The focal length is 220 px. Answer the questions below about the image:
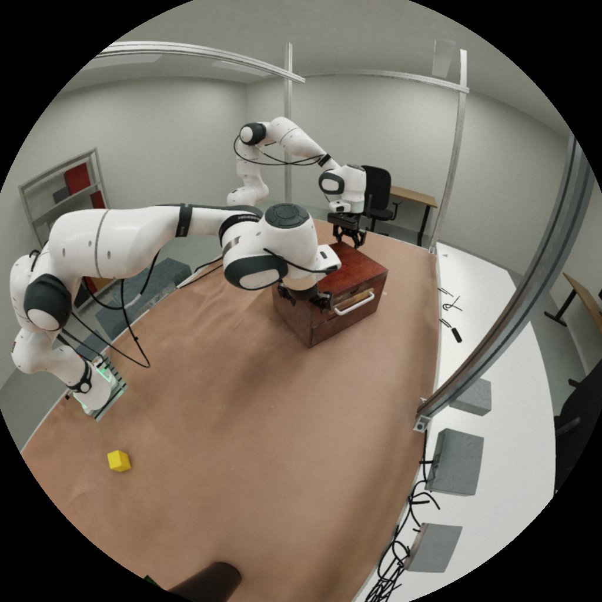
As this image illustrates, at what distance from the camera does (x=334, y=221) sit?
77.7 centimetres

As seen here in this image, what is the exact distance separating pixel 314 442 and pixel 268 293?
644mm

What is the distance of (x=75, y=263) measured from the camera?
19.3 cm

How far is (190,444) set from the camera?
474 millimetres

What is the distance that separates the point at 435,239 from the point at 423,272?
35.2 cm

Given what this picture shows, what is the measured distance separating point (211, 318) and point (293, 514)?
2.447ft

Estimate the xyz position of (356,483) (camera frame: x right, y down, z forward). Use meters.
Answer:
(0.142, 0.465, 0.414)

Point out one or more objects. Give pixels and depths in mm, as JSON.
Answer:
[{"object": "yellow block", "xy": [114, 458], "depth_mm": 345}]

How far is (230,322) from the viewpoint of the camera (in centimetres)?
83.4

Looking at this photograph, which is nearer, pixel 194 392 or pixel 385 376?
pixel 194 392

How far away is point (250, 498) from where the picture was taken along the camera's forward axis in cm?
38.0

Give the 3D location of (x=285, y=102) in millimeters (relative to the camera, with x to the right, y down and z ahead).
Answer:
(-110, -1397, 1105)

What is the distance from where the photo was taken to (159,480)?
373 millimetres

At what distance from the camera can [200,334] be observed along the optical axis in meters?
0.783

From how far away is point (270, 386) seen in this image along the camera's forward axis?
637 mm

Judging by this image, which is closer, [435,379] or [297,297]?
[297,297]

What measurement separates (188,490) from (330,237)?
147.1 cm

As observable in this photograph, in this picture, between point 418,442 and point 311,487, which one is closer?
point 311,487
